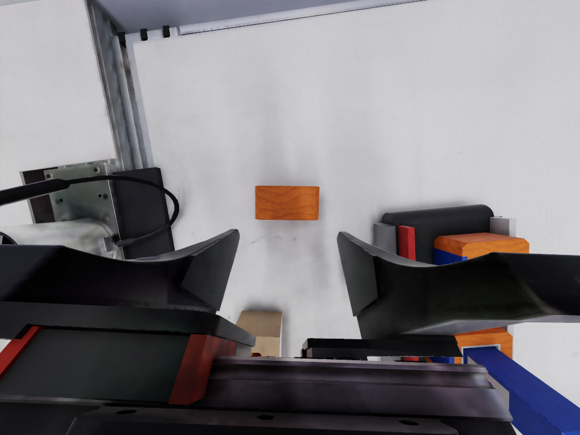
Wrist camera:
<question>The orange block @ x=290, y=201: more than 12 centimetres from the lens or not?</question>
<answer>yes</answer>
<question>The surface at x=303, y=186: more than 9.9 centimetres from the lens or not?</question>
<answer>yes</answer>
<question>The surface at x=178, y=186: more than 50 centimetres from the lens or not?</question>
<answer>no</answer>
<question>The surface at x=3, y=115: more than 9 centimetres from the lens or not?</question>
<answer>yes</answer>
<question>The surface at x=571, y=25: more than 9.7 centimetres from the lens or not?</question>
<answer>yes</answer>
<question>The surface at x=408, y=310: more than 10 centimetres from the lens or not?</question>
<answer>no</answer>
